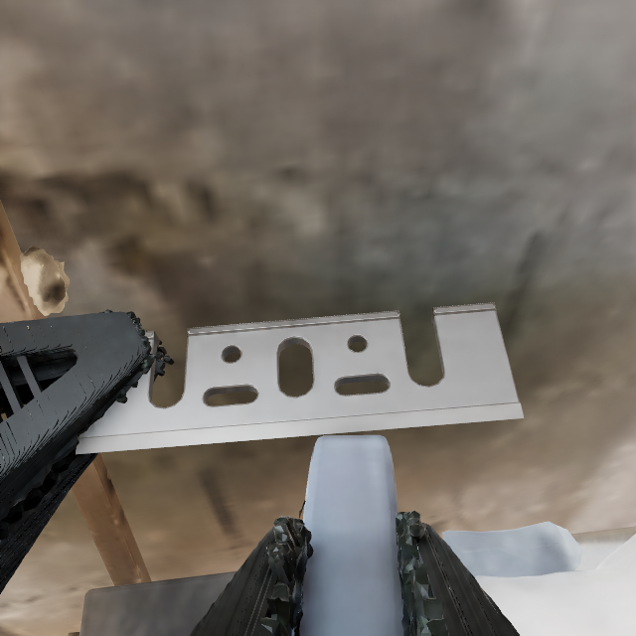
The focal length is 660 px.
the point at (109, 560)/the slotted metal plate seen at (473, 332) closer to camera:
the slotted metal plate seen at (473, 332)
viewer distance to the point at (285, 633):
0.067 m
distance the point at (246, 561) to the slotted metal plate seen at (473, 332):
0.086 m
range the point at (448, 610) to the point at (285, 633):
0.016 m
farther target (the point at (448, 610), the point at (383, 530)):
the point at (383, 530)
line length the point at (383, 530) to the point at (109, 560):
0.301 m
